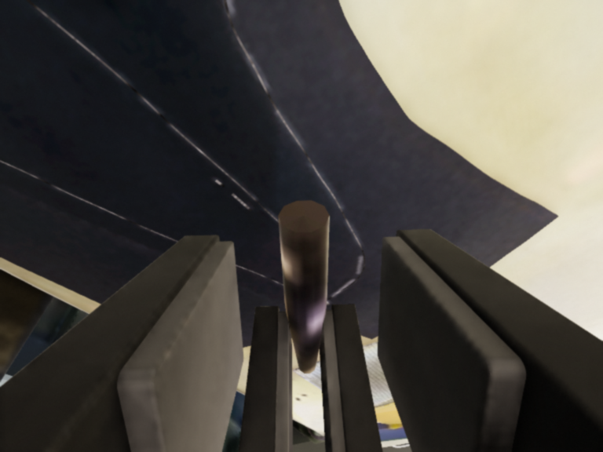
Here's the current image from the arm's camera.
Query: Could you estimate how far the slim tapered rod at x=301, y=291 is from the camera in centimeters? Leave out the unit.
Result: 7.6
Query: Check: point x=175, y=140 nearer than 10 centimeters to camera? Return a boolean.
Result: False
Query: Work out how far point x=260, y=74 is from the camera's viewpoint. I need it in centimeters. Leave out the unit.
Result: 15.5
Query: point x=201, y=88 further from lens than point x=19, y=234
Return a boolean.
Result: False
